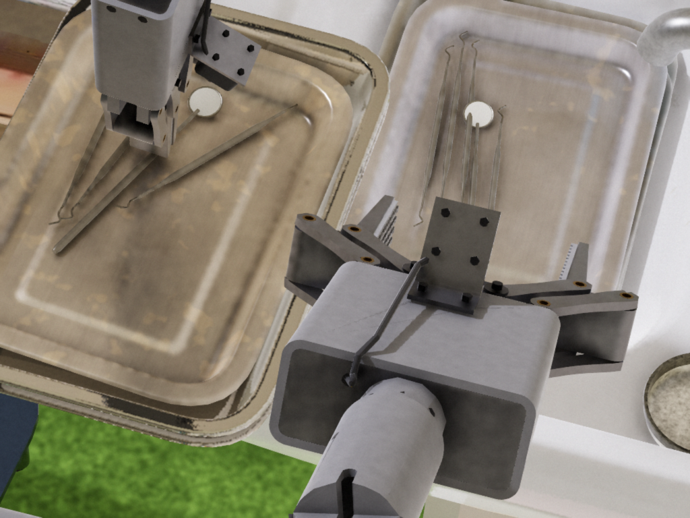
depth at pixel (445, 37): 1.67 m
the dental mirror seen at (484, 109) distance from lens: 1.63 m
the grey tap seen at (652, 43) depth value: 1.46 m
